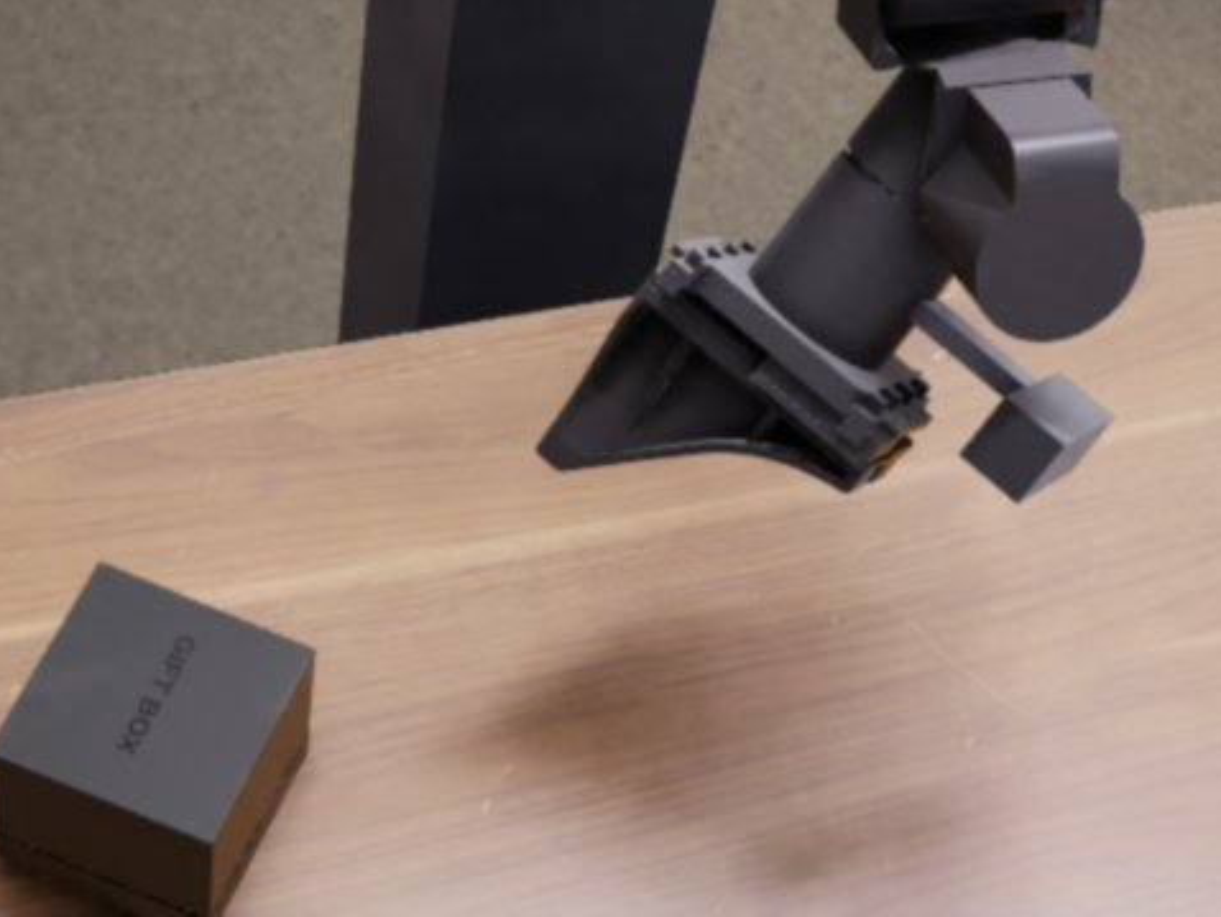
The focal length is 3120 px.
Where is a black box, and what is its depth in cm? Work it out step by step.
Pixel: (123, 724)
Edge pixels: (93, 870), (203, 603)
Apparent span = sqrt((203 - 93)^2 + (870 - 603)^2) = 289 px
Actual span: about 10.4 cm
Distance from the camera = focal length * actual span / apparent span = 3120 * 10.4 / 289 = 112.3 cm
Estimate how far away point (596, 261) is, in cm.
174.7
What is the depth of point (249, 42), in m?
2.562
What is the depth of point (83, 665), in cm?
112.1
